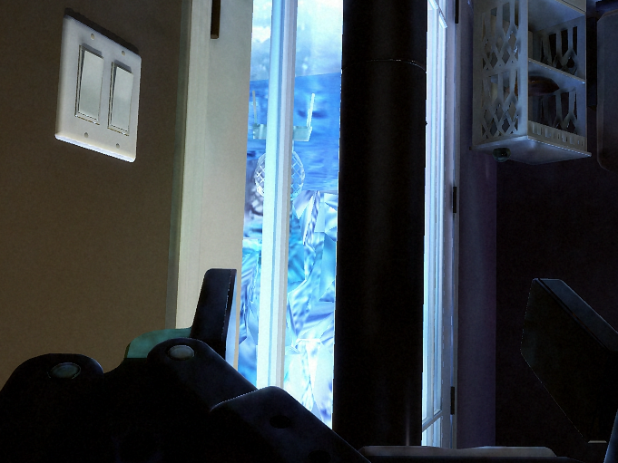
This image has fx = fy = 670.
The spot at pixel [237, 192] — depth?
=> 36.0 inches
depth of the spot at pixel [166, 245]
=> 29.7 inches
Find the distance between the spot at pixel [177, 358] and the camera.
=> 4.4 inches
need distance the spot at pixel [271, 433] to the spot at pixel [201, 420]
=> 0.6 inches
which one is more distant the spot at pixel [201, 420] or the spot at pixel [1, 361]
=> The spot at pixel [1, 361]
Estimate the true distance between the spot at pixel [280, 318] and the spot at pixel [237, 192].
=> 9.5 inches
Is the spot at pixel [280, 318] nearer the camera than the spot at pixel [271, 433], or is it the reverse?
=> The spot at pixel [271, 433]
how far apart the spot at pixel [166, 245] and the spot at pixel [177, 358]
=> 25.9 inches
